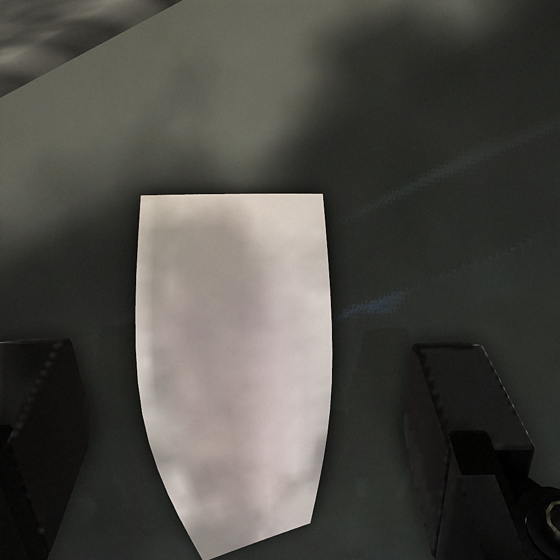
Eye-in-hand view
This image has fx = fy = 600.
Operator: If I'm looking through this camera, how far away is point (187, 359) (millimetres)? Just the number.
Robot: 92
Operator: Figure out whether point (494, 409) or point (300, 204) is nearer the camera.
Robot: point (494, 409)
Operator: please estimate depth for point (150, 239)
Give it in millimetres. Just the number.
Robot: 92
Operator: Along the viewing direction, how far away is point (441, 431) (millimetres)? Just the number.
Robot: 62
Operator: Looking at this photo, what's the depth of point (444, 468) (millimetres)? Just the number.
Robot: 61
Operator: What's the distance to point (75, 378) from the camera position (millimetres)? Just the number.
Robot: 77
